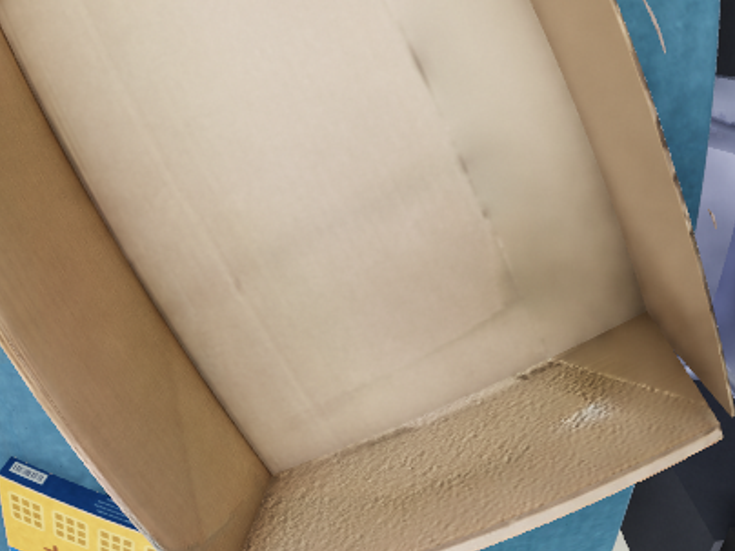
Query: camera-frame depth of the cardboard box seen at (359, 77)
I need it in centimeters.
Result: Looks like 28.9 centimeters.
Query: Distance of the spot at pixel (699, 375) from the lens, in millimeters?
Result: Somewhere near 267 millimeters.
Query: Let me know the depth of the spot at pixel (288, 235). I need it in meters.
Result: 0.320 meters.
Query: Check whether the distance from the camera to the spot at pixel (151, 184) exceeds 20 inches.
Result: No
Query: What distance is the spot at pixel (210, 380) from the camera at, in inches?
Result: Around 14.0 inches.
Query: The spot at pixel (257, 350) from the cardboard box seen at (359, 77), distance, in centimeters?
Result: approx 16.4 centimeters
